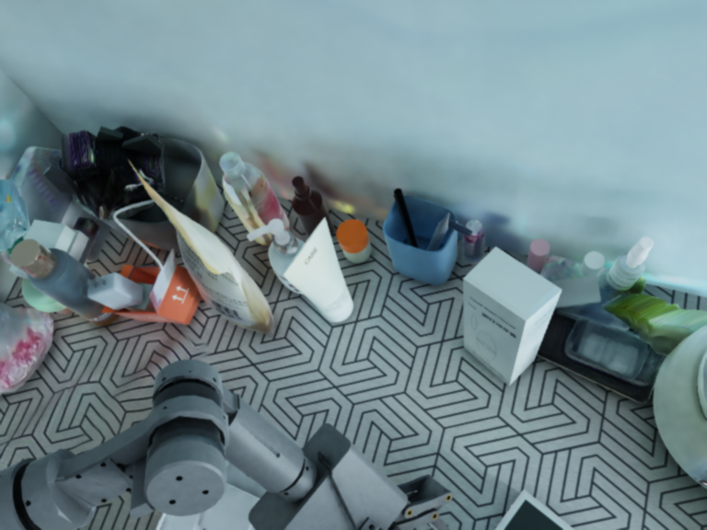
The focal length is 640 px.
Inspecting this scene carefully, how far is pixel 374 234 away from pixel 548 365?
272 mm

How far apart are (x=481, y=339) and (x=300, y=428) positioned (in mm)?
241

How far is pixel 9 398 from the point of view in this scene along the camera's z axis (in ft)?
2.72

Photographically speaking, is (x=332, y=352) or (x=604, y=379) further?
(x=332, y=352)

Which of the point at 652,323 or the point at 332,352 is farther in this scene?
the point at 332,352

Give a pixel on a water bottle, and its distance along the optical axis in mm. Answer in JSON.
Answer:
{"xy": [257, 205], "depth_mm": 763}

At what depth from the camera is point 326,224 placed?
66.7cm

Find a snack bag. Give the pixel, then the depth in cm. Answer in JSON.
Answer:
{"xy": [213, 265], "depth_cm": 63.6}

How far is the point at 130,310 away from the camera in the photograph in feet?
2.66

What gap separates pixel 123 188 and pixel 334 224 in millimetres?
268

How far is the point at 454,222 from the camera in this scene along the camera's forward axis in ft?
2.32

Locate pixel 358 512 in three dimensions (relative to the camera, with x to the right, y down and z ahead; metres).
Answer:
(0.004, 0.199, 0.516)

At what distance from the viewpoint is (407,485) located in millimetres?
587

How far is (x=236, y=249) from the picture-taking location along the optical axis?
0.86 meters

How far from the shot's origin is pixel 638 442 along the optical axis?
68.6cm

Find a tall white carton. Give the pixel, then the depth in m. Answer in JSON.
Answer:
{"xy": [494, 317], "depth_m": 0.593}

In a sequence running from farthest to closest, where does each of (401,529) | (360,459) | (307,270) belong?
(307,270)
(401,529)
(360,459)

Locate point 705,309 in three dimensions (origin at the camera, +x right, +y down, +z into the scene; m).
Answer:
(0.402, 0.051, 0.731)

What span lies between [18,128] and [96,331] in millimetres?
294

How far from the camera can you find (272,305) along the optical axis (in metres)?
0.82

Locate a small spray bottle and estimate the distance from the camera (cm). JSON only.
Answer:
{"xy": [620, 270], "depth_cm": 68.6}
